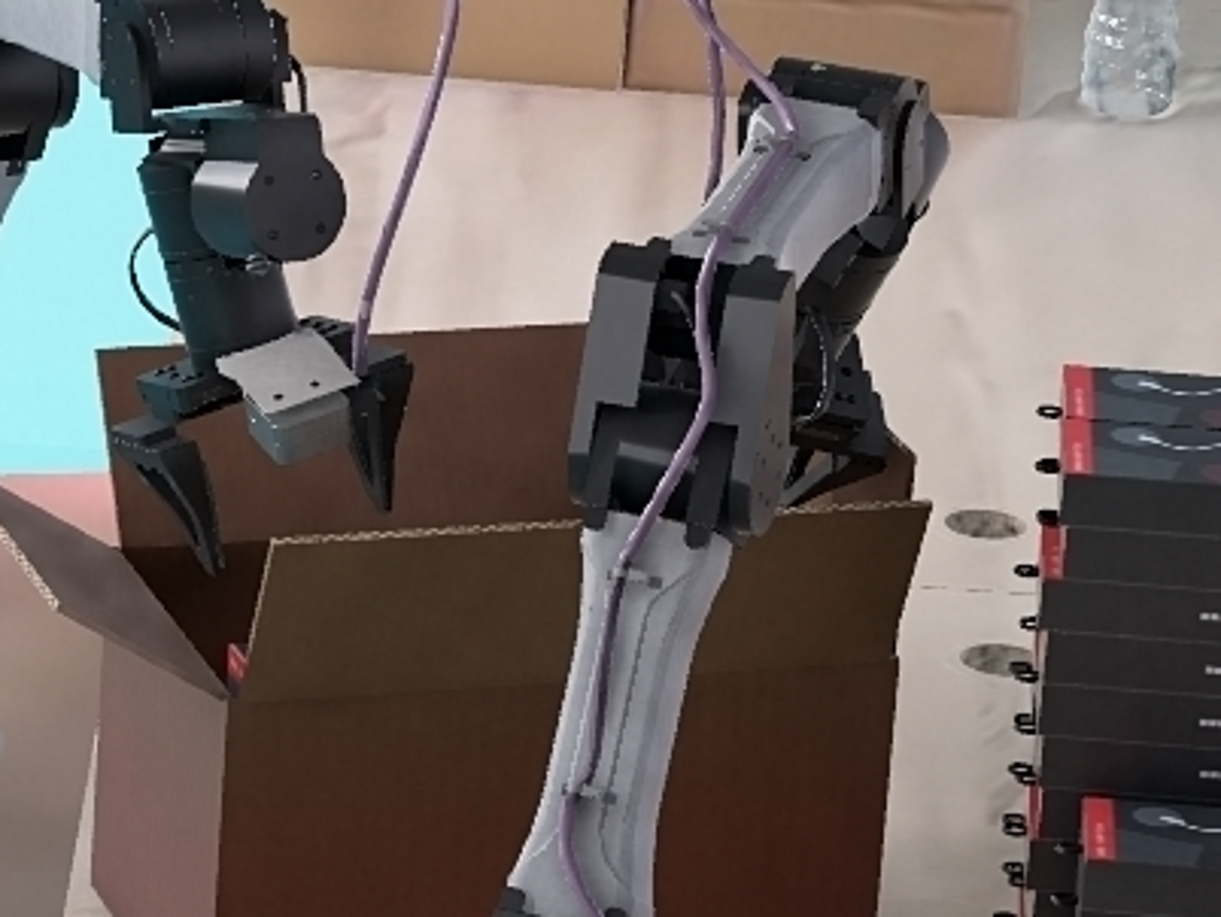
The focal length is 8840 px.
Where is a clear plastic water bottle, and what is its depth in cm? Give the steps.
Pixel: (1122, 56)
Endpoints: (1085, 59), (1177, 59)
Size in pixels = 1177 - 1085 = 92 px
Actual size ≈ 6.1 cm
Distance from the camera = focal length · actual size / size in pixels = 8840 · 6.1 / 92 = 586.1 cm
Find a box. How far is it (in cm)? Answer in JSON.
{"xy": [1119, 384], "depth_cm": 436.9}
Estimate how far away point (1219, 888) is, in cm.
423.3
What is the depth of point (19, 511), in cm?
448.9
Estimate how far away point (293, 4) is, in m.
5.903
